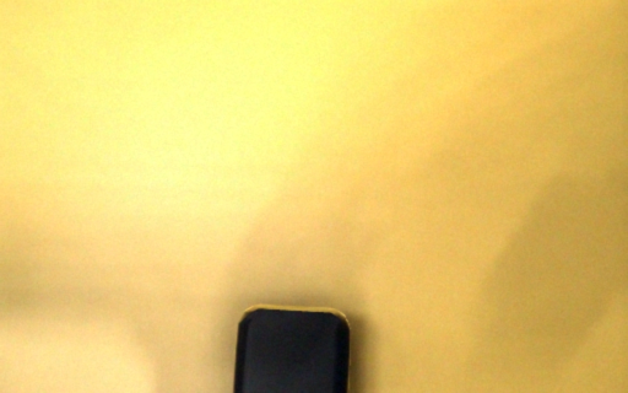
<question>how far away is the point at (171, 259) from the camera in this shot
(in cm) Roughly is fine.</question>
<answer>11 cm.</answer>
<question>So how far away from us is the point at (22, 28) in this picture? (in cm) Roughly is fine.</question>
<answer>11 cm.</answer>
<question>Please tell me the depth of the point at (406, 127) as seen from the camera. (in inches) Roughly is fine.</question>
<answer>4 in.</answer>
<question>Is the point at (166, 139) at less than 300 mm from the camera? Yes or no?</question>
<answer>Yes.</answer>
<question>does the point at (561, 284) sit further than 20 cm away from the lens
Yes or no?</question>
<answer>No.</answer>
